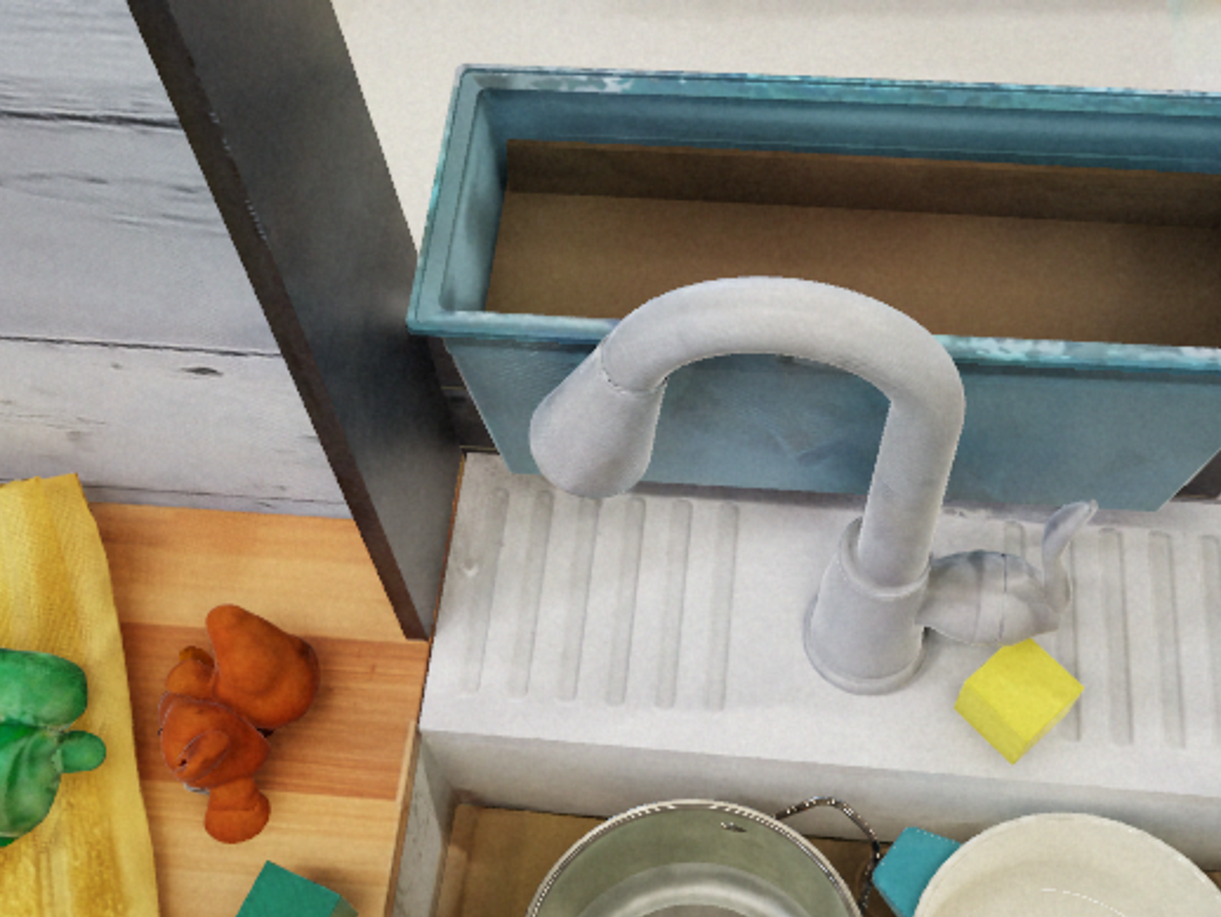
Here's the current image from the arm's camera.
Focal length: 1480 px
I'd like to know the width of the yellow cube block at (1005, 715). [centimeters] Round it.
4cm

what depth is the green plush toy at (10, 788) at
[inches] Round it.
20in

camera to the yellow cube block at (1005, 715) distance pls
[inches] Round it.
20in

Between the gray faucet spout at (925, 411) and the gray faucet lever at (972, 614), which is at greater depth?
the gray faucet lever

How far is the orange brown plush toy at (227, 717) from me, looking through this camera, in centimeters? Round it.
52cm

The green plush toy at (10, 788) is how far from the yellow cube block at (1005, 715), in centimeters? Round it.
34cm

